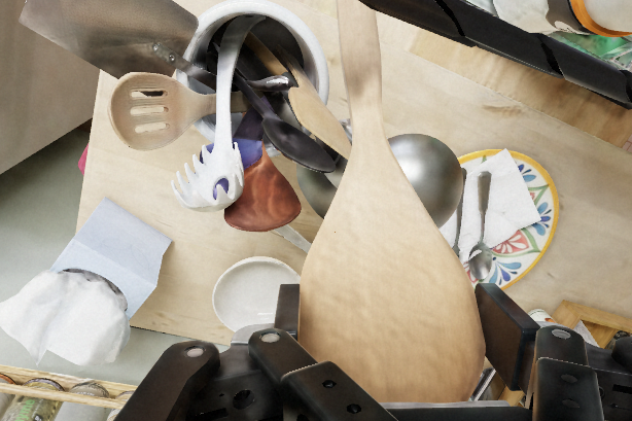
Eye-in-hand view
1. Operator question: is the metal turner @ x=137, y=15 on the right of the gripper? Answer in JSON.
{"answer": false}
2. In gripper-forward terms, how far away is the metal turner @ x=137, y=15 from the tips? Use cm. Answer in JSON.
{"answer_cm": 26.0}
